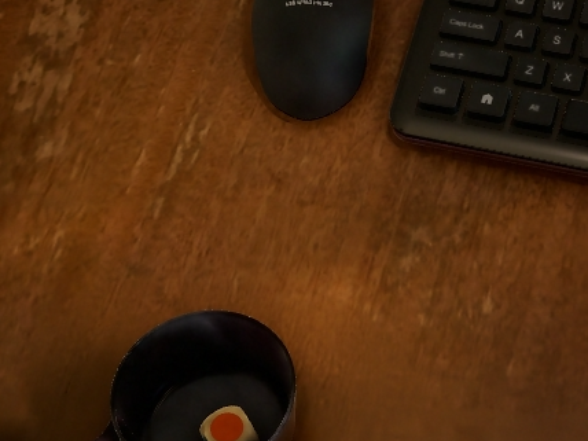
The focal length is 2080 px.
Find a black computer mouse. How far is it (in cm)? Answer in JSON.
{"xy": [302, 72], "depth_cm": 102.1}
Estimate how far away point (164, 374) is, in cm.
95.9
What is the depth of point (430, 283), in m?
0.98
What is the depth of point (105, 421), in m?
0.96
